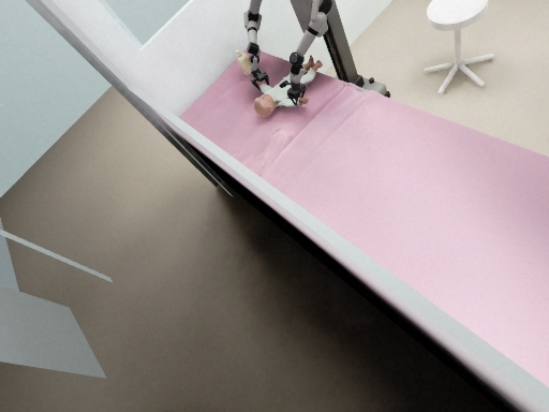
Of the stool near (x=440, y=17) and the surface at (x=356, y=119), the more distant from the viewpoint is the stool near (x=440, y=17).
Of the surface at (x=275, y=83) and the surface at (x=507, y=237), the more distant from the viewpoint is the surface at (x=275, y=83).
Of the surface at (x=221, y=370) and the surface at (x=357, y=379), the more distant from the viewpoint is the surface at (x=221, y=370).
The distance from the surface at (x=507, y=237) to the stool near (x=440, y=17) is 1.60m.
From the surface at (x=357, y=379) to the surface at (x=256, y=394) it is 0.62m.
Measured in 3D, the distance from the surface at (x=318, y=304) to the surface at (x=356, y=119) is 1.16m.
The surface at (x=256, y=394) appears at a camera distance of 2.23m.
